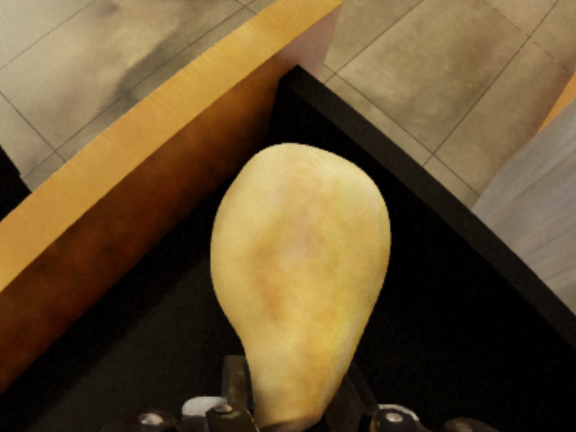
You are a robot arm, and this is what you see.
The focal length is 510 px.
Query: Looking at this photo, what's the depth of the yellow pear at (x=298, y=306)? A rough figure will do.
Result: 15 cm
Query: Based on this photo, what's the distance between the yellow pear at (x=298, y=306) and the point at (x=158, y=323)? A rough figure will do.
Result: 10 cm
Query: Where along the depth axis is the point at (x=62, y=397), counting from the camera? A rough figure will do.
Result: 20 cm
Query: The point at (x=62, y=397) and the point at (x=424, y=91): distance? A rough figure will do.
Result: 118 cm
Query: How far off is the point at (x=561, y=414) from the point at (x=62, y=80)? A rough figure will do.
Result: 117 cm
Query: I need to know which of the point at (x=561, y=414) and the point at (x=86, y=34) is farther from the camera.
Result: the point at (x=86, y=34)
